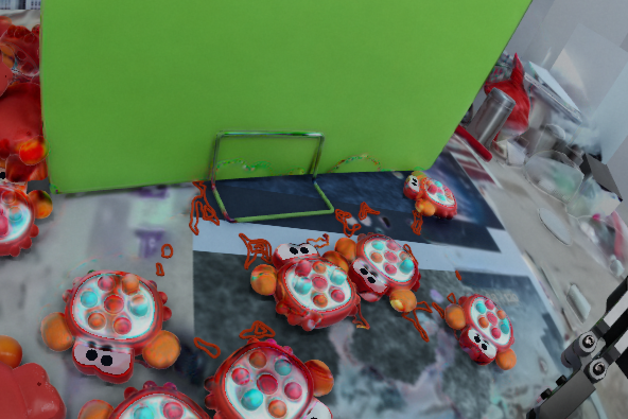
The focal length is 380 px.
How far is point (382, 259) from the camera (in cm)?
42.2
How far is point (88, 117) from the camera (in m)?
0.314
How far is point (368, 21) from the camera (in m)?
0.372
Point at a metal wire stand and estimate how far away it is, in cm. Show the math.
Position in the image: (262, 133)
Edges: (266, 130), (274, 219)
Size in pixels = √((274 − 266)² + (219 − 130)²) = 89 px
True size ≈ 10.5 cm
Distance from the camera = focal length × true size ÷ size in pixels = 380 × 10.5 ÷ 89 = 44.8 cm
